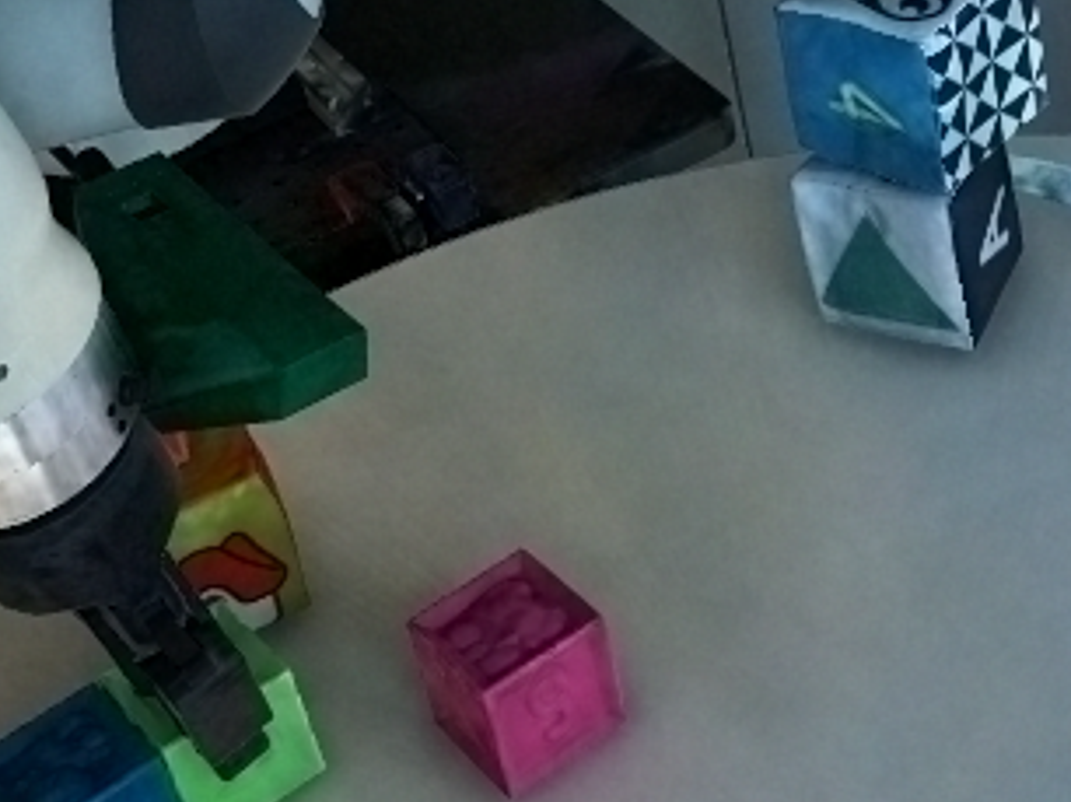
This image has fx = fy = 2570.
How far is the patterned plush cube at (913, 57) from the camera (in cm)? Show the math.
Actual size ≈ 11.9 cm
Edge pixels: (780, 33), (1045, 81)
Size in pixels = √((1045 - 780)² + (81 - 33)²) = 269 px
Depth = focal length · actual size / size in pixels = 2570 · 11.9 / 269 = 113.7 cm
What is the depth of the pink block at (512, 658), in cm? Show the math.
Actual size ≈ 7.6 cm
Edge pixels: (463, 585), (577, 755)
Size in pixels = √((577 - 463)² + (755 - 585)²) = 205 px
Depth = focal length · actual size / size in pixels = 2570 · 7.6 / 205 = 95.3 cm
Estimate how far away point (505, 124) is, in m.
1.455
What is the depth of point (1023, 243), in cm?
117.4
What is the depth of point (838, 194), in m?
1.096
